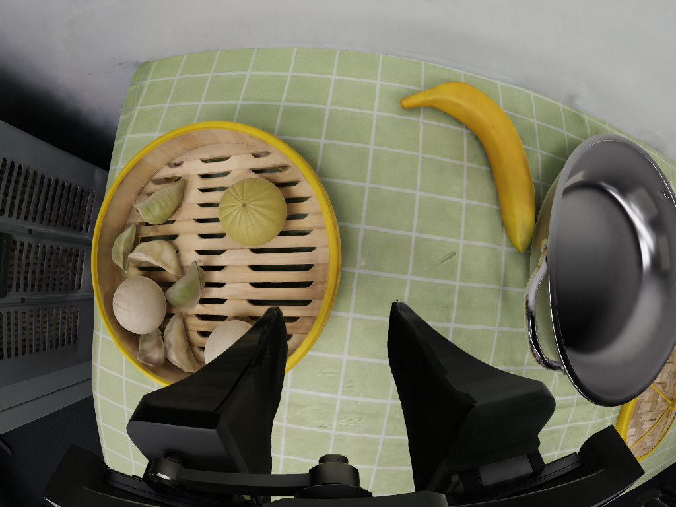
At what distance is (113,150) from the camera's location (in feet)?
0.925

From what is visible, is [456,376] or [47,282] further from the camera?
[47,282]

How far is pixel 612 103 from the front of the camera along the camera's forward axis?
245 mm

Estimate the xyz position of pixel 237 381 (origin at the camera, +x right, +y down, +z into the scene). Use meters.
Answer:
(-0.025, 0.031, 0.066)

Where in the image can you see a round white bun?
(142, 303)

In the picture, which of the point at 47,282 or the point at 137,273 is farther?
the point at 47,282

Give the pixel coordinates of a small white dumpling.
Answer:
[146,251]

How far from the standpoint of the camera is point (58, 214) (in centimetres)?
35.9

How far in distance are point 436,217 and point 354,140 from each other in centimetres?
10.6

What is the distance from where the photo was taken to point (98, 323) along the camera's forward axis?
0.270 m

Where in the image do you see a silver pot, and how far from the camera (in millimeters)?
(592, 333), 255 millimeters

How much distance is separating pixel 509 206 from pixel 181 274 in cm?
29.9

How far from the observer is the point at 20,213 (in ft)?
0.900

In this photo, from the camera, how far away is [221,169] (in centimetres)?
24.7

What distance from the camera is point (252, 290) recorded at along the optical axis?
9.38 inches

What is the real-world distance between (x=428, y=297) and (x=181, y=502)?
249 mm

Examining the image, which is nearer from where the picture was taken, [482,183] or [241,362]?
[241,362]

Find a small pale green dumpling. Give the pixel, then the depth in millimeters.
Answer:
(186, 298), 221 millimeters

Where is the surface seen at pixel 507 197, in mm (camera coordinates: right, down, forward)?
(155, -52, 243)

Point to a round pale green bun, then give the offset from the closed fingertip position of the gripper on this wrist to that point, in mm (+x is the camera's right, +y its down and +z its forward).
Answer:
[264, 210], offset (-52, -57, 89)

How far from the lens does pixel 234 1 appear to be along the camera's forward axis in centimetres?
21.6

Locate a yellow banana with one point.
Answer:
(515, 208)

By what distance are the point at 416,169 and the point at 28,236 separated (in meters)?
0.550
